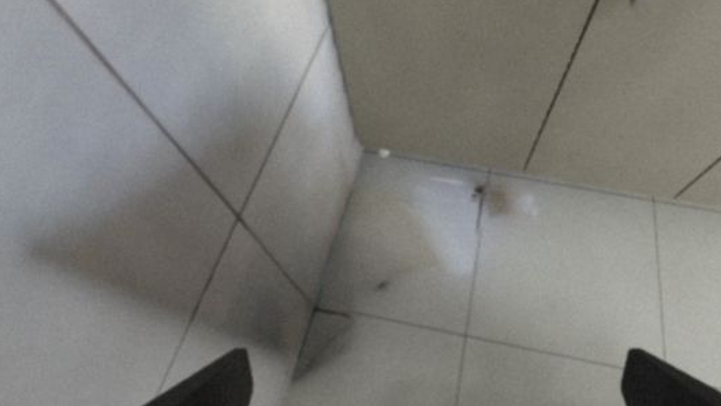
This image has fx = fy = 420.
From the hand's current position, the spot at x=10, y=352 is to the left.
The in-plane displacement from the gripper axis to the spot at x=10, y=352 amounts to 0.303 meters to the left and 0.136 meters down.
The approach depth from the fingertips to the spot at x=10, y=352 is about 0.154 meters.
